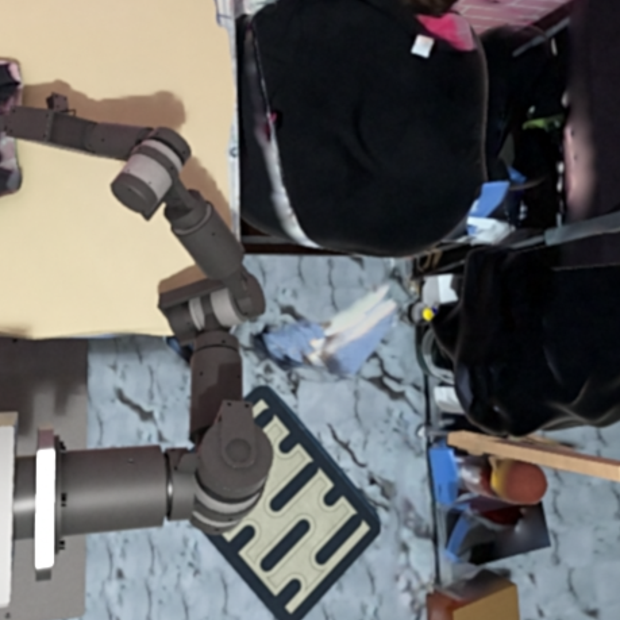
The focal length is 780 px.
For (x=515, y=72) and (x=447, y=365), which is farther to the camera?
(x=447, y=365)

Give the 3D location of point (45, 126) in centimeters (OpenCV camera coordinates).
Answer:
(-34.3, -23.8, 98.9)

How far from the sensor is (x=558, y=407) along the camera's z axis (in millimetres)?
1716

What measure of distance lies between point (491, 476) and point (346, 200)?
83.6 centimetres

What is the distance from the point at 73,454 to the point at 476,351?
1.11 m

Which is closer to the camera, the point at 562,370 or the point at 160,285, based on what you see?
the point at 160,285

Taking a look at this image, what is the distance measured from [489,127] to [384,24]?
0.42 meters

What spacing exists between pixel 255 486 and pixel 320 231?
2.579ft

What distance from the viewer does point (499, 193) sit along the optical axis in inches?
64.51

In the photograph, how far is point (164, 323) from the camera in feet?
4.09

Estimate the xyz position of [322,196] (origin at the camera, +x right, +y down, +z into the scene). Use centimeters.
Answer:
(2.4, -22.6, 154.0)

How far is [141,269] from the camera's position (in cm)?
123.8

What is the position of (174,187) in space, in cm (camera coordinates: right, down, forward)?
(-17.0, -15.5, 97.0)

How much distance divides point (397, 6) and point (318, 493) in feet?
4.15

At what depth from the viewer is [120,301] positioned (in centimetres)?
122.4

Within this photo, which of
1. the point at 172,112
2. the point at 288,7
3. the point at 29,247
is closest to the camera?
the point at 29,247

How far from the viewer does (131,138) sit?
0.98 metres

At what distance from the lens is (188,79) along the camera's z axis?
1.28 metres

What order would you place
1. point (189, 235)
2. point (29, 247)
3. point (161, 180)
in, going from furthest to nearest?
point (29, 247), point (189, 235), point (161, 180)

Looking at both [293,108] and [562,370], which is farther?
[562,370]

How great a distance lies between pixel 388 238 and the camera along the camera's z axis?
163.7 cm

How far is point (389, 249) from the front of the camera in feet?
5.47

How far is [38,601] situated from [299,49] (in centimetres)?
119.1
